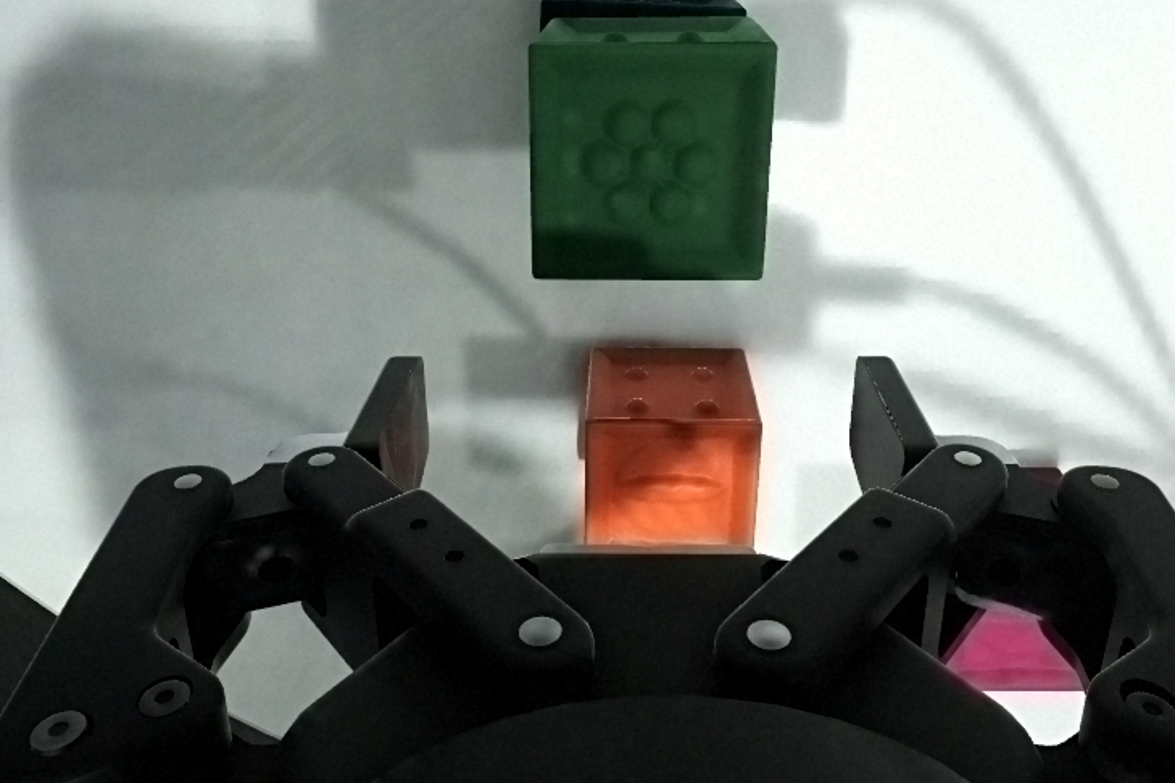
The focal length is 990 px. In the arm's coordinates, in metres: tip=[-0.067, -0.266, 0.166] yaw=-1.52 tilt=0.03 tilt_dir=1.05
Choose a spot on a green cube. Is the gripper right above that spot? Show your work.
Green cube: at (635, 107)
Spot straight below the gripper: (640, 205)
Gap right in the picture ≈ 0.000 m
Gap up in the picture ≈ 0.052 m
Picture right, in the arm's axes = (cos(yaw), sin(yaw)) = (cos(-1.52), sin(-1.52)) = (0.051, -0.999)
Picture up, in the arm's axes = (-sin(yaw), cos(yaw)) = (0.999, 0.051)
Move = gap right × picture right + gap up × picture up = 0.000 × (0.051, -0.999) + 0.052 × (0.999, 0.051) = (0.052, 0.003) m
New position = tip + move = (-0.067, -0.266) + (0.052, 0.003) = (-0.015, -0.263) m
Distance to move = √(0.052² + 0.003²) = 0.052 m
Lined up (within 0.02 m)? 0.052 ≥ 0.02, so no
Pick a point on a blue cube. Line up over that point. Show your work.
Blue cube: at (553, 5)
Spot straight below the gripper: (640, 205)
Gap right in the picture ≈ -0.023 m
Gap up in the picture ≈ 0.069 m
Picture right, in the arm's axes = (cos(yaw), sin(yaw)) = (cos(-1.52), sin(-1.52)) = (0.051, -0.999)
Picture up, in the arm's axes = (-sin(yaw), cos(yaw)) = (0.999, 0.051)
Move = gap right × picture right + gap up × picture up = -0.023 × (0.051, -0.999) + 0.069 × (0.999, 0.051) = (0.068, 0.026) m
New position = tip + move = (-0.067, -0.266) + (0.068, 0.026) = (0.001, -0.240) m
Distance to move = √(0.068² + 0.026²) = 0.073 m
Lined up already (within 0.02 m)? 0.073 ≥ 0.02, so no
